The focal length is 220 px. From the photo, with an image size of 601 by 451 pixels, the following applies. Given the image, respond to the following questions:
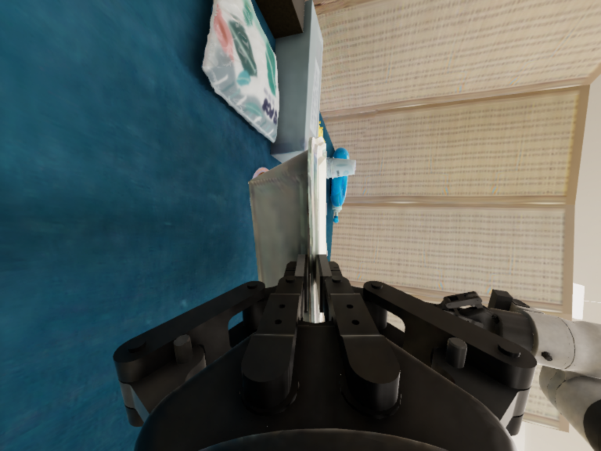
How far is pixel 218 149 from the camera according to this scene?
26.0 centimetres

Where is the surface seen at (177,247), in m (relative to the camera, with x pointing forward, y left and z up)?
(0.213, 0.117, -0.020)

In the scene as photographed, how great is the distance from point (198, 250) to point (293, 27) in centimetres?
36.7

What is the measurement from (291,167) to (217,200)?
0.479 feet

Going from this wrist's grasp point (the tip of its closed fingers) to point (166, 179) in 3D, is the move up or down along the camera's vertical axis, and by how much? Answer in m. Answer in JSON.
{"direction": "up", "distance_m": 0.072}

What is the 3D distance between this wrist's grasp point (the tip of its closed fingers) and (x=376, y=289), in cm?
5.5

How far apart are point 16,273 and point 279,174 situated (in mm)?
151

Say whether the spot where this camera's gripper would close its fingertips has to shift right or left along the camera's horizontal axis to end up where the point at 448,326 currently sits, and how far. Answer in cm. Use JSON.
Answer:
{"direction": "right", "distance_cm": 4.3}

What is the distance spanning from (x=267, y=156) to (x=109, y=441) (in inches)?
14.01

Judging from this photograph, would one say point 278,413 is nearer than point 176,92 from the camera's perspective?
Yes

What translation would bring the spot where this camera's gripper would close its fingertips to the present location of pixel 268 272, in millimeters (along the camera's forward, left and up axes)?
(34, 34, -7)

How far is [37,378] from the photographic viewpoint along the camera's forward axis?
0.417ft

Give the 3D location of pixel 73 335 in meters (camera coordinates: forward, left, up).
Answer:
(0.141, 0.143, -0.069)

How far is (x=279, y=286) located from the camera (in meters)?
0.107

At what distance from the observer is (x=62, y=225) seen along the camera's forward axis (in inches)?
5.25

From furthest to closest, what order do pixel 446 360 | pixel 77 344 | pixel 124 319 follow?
pixel 124 319
pixel 77 344
pixel 446 360

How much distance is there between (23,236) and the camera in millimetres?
119

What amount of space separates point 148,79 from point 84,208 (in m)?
0.111

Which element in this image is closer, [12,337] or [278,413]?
[278,413]

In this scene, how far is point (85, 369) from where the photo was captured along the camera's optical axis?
0.148 metres

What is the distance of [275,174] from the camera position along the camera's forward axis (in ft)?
0.511

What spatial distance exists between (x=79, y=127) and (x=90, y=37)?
2.27 inches

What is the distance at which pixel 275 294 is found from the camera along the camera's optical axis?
0.297 feet

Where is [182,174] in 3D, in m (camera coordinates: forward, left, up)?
(0.214, 0.112, 0.048)

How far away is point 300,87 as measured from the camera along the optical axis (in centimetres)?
36.2

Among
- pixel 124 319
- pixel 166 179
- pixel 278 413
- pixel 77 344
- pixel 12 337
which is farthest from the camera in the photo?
pixel 166 179

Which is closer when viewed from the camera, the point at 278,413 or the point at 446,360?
the point at 278,413
